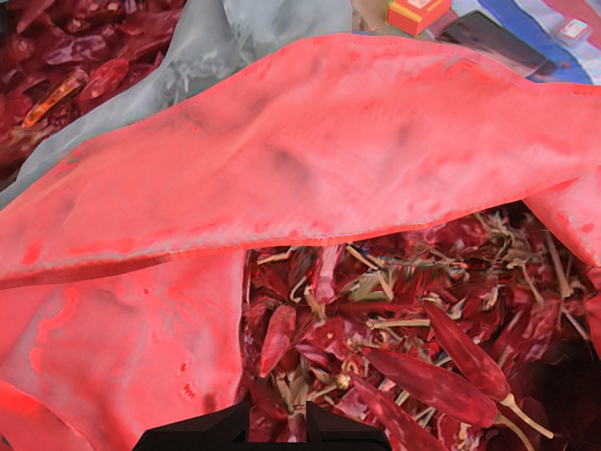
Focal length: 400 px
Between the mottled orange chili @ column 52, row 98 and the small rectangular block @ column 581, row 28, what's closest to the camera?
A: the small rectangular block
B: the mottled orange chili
B
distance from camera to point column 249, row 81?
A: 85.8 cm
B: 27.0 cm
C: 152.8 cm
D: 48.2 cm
B
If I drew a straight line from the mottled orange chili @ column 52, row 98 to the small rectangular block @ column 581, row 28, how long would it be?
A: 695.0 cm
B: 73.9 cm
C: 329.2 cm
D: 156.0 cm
B
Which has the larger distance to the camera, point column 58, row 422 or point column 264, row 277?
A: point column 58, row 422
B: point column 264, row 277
B
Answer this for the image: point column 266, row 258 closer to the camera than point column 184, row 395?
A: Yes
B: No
B
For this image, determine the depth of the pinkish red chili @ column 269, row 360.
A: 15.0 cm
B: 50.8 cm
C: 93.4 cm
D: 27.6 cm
D
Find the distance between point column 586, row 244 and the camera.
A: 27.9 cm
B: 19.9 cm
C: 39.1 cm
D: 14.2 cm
A
